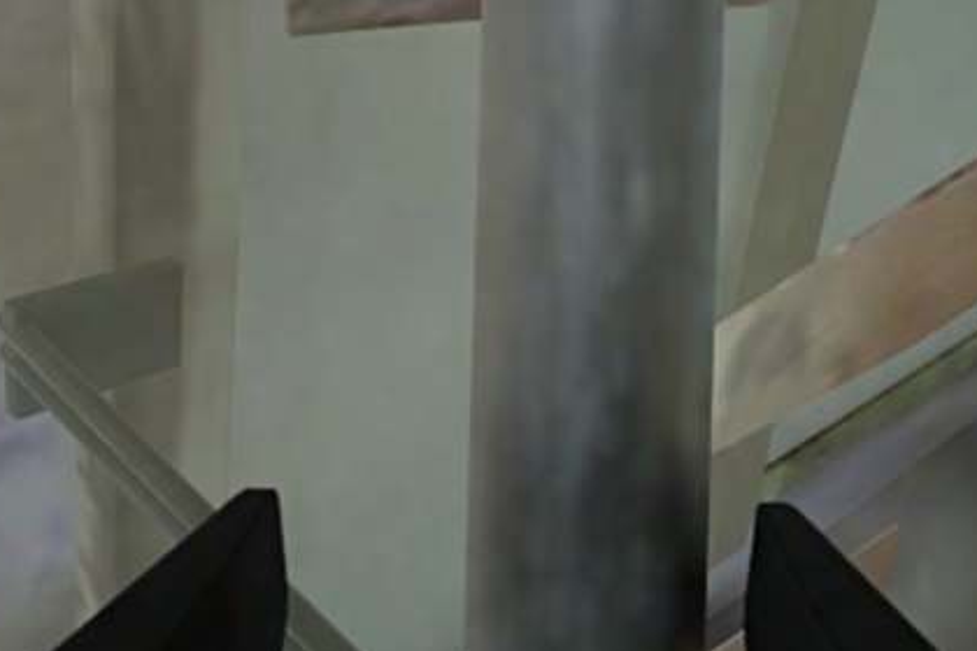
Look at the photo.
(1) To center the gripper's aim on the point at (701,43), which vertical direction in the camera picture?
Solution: Up
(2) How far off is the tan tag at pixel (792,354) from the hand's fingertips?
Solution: Approx. 11.4 cm
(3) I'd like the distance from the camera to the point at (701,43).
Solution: Approx. 9.5 cm
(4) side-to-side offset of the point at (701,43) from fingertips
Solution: 1.4 cm to the right
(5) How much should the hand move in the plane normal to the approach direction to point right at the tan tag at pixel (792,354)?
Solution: 4.4 cm to the right, 4.6 cm down
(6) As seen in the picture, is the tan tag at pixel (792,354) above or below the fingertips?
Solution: Above
